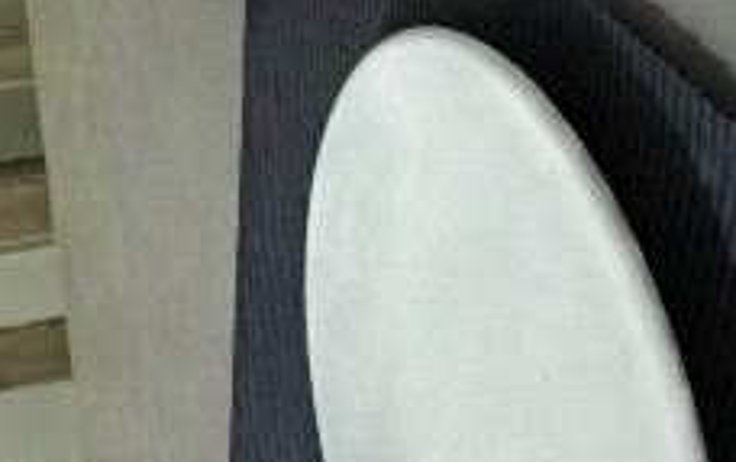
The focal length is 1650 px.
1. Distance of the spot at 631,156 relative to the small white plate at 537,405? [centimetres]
4.8
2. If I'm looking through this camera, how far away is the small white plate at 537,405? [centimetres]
25.6
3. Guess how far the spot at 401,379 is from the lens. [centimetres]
30.5
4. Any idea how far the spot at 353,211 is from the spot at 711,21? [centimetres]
10.7
